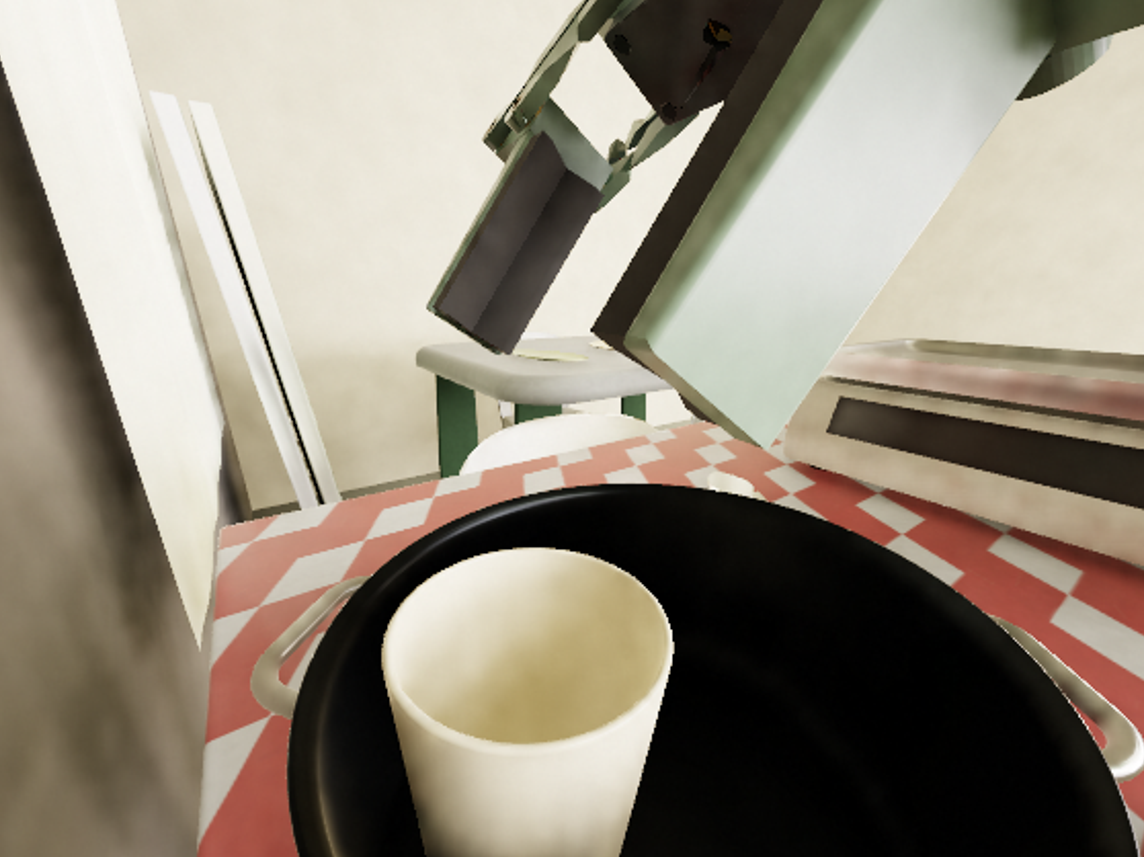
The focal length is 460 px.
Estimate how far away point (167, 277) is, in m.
0.783
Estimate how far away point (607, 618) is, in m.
0.136
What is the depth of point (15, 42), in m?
0.304
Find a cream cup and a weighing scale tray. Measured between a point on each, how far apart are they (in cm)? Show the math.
Cream cup: at (532, 825), depth ≈ 8.7 cm
Weighing scale tray: at (1069, 382), depth ≈ 30.8 cm
Offset across the image ≈ 35.4 cm
Depth offset = 30.8 - 8.7 = 22.1 cm
Distance = √(offset across the image² + depth offset²) = √(35.4² + 22.1²) = 41.7 cm
